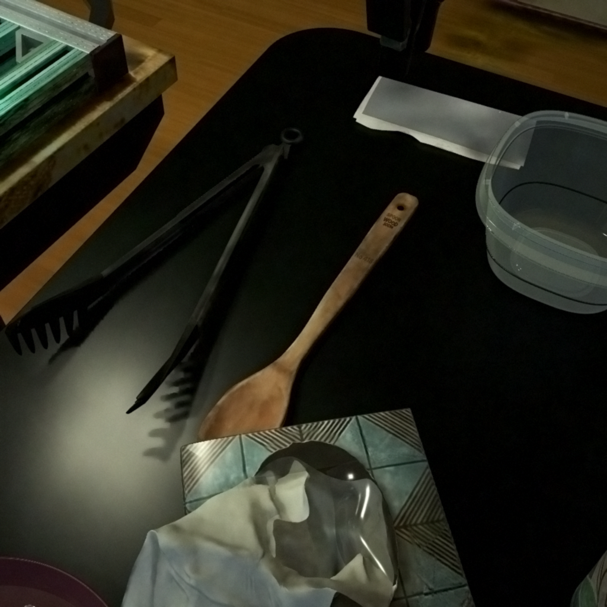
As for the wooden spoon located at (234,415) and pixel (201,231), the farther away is pixel (201,231).
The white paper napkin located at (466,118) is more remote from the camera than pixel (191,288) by 0.139 meters.
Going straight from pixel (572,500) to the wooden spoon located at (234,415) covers 0.229 meters.
